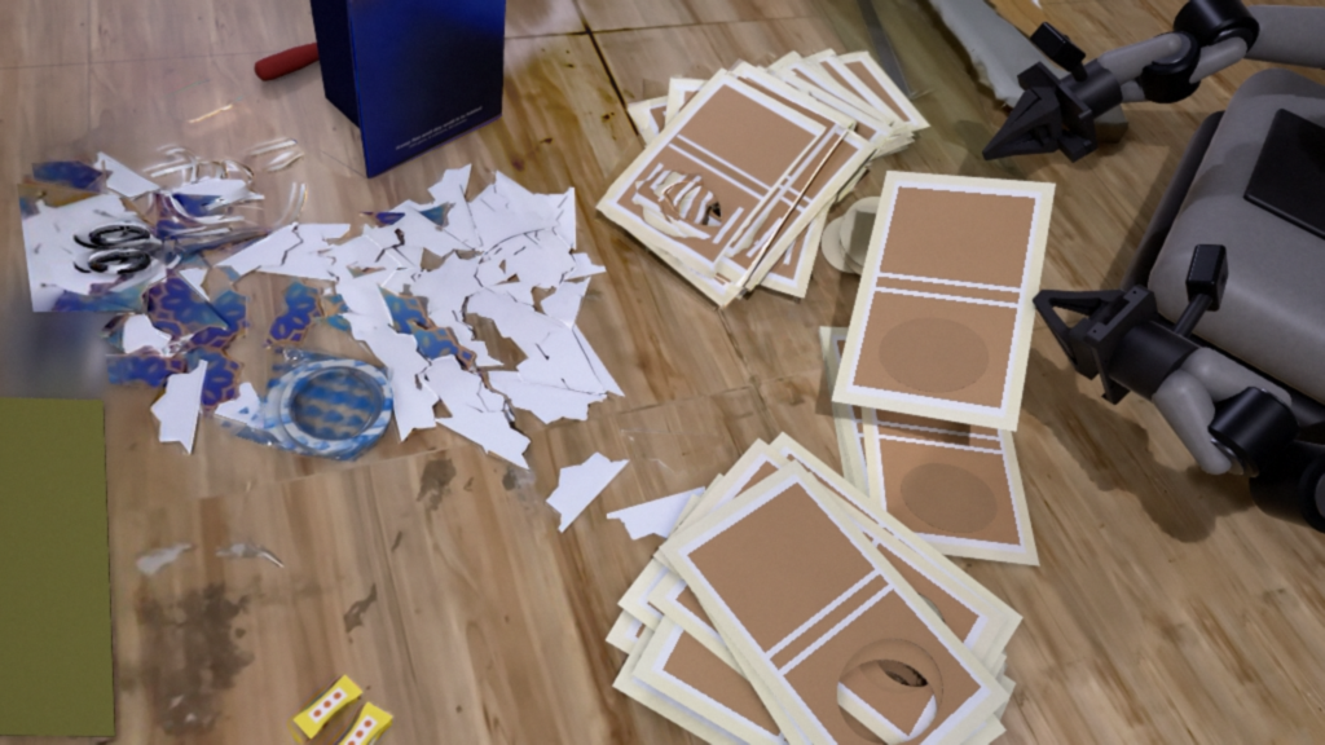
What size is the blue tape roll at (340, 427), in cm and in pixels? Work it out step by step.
True size ≈ 12.2 cm
Opposite edges: (264, 394), (391, 420)
Apparent size = sqrt((391 - 264)^2 + (420 - 394)^2) = 130 px
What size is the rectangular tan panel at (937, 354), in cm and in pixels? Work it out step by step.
True size ≈ 9.6 cm
Opposite edges: (878, 354), (988, 354)
Apparent size = 988 - 878 = 110 px
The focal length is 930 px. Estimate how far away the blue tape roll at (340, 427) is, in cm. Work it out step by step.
Depth = focal length * true size / apparent size = 930 * 12.2 / 130 = 87.3 cm
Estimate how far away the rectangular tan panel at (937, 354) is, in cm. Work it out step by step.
Depth = focal length * true size / apparent size = 930 * 9.6 / 110 = 81.2 cm
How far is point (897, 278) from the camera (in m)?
0.89
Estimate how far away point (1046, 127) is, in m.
1.01
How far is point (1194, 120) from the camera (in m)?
1.38
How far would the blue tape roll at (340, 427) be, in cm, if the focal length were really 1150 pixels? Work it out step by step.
Depth = focal length * true size / apparent size = 1150 * 12.2 / 130 = 107.9 cm
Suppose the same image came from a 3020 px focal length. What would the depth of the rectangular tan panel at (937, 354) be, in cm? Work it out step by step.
Depth = focal length * true size / apparent size = 3020 * 9.6 / 110 = 263.6 cm
